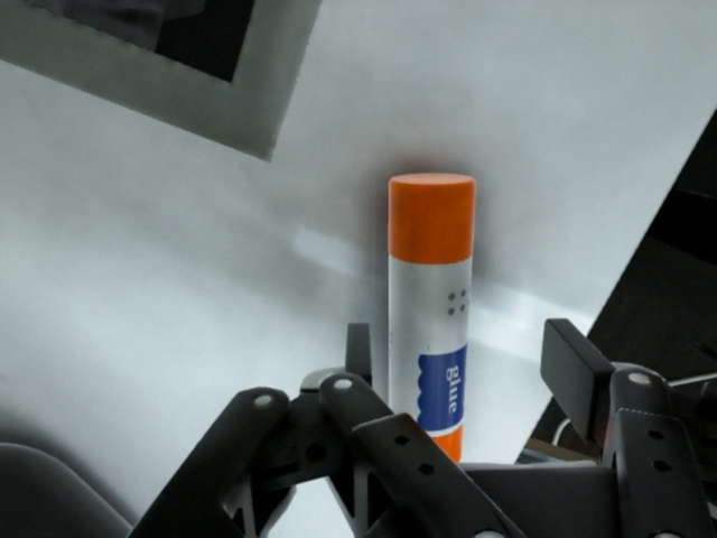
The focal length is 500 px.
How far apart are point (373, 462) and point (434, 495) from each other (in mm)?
16

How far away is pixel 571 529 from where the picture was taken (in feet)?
0.266

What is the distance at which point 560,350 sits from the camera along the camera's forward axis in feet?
0.495

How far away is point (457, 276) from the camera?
154mm

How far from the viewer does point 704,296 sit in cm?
112.0

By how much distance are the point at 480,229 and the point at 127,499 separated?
183 mm

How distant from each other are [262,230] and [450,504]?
12.0cm

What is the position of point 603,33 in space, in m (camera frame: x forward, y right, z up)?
(0.157, 0.077, 0.074)

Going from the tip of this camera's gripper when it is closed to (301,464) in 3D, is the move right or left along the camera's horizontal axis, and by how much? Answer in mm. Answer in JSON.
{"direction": "left", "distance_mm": 46}

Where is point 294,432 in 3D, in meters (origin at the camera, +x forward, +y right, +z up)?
(0.114, -0.015, -0.037)

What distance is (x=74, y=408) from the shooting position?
0.197 metres

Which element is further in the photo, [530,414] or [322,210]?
[530,414]

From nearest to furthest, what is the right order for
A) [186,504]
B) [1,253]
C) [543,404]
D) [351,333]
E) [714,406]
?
[186,504]
[714,406]
[351,333]
[1,253]
[543,404]

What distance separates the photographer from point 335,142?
166mm

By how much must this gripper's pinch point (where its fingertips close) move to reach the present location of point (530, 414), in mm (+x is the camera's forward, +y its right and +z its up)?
(29, 36, -34)

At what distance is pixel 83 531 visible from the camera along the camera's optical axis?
0.603 ft

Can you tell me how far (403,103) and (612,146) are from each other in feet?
0.235

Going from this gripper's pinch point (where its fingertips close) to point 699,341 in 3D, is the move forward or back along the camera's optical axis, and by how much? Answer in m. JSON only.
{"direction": "forward", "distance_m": 0.984}

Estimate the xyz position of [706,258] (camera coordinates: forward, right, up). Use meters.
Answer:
(0.615, 0.429, 0.013)

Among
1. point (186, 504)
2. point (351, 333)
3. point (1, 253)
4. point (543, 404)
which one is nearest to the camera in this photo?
point (186, 504)

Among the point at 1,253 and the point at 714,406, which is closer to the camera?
the point at 714,406

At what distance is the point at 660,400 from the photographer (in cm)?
11.1

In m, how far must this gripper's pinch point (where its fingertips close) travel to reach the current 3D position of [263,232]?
0.076

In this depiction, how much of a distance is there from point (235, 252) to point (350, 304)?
45mm

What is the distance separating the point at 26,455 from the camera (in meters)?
0.188

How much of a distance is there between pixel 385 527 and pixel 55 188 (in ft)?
0.509

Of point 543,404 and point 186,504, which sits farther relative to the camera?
point 543,404
